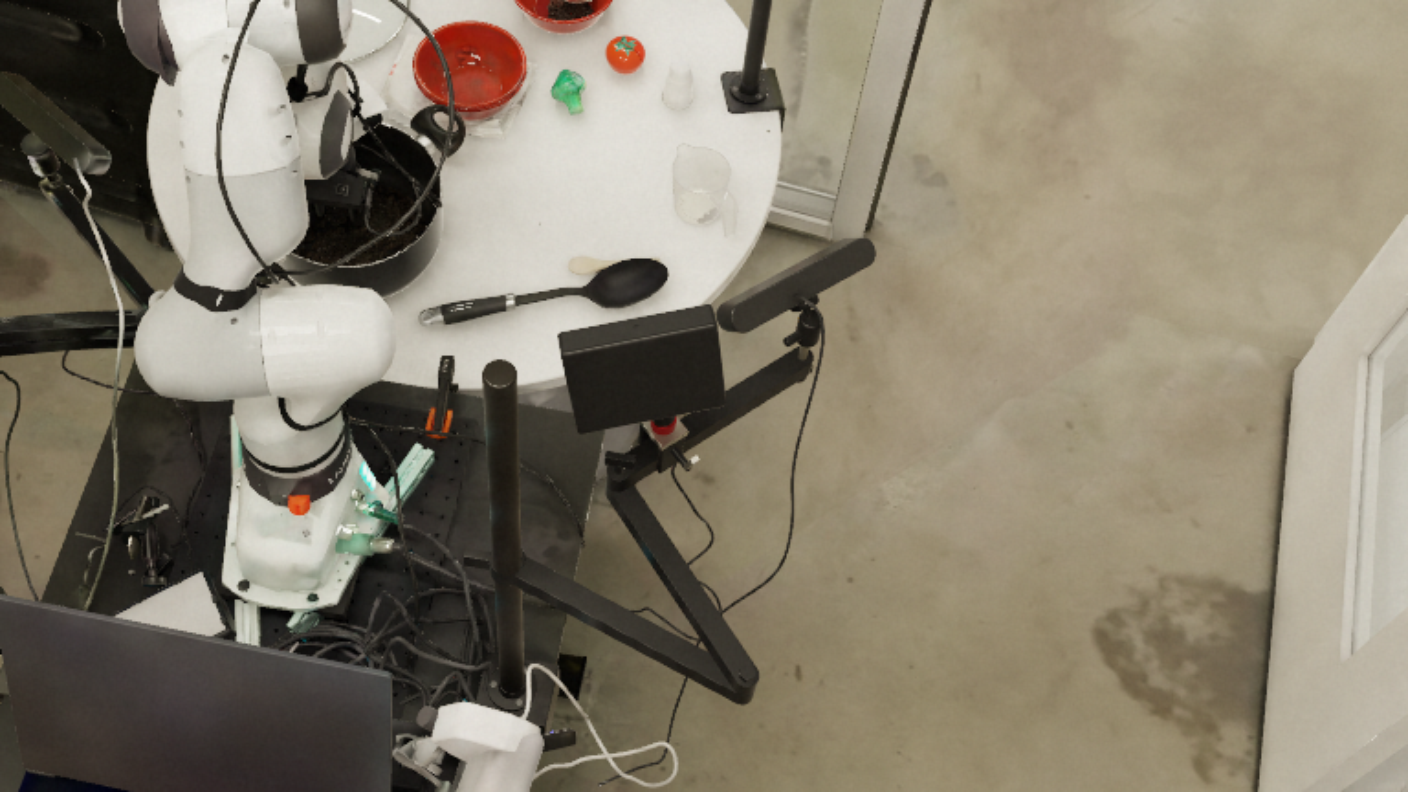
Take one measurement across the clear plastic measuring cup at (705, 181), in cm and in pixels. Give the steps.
Actual span ≈ 10.9 cm
Endpoints: (705, 146), (705, 225)
Span in pixels = 225 − 146 = 79 px
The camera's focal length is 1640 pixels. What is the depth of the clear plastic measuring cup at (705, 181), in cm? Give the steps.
Depth = focal length × actual span / span in pixels = 1640 × 10.9 / 79 = 226.3 cm
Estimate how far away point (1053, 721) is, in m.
2.743
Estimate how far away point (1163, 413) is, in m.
3.062
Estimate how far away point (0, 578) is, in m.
2.740
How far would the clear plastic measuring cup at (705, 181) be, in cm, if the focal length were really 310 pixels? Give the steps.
Depth = focal length × actual span / span in pixels = 310 × 10.9 / 79 = 42.8 cm
